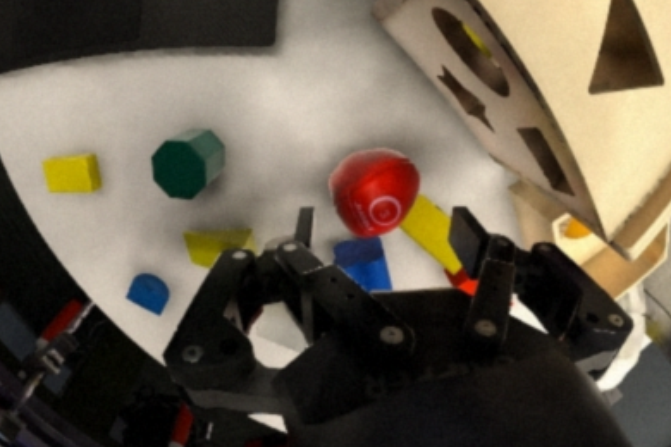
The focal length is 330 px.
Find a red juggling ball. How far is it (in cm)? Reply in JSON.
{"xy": [381, 207], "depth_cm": 17.9}
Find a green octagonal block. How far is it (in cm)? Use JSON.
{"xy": [190, 155], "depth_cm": 18.0}
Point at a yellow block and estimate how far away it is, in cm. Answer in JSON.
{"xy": [64, 181], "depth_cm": 21.1}
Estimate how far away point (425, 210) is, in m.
0.23
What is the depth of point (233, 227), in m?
0.24
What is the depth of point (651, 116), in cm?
8.3
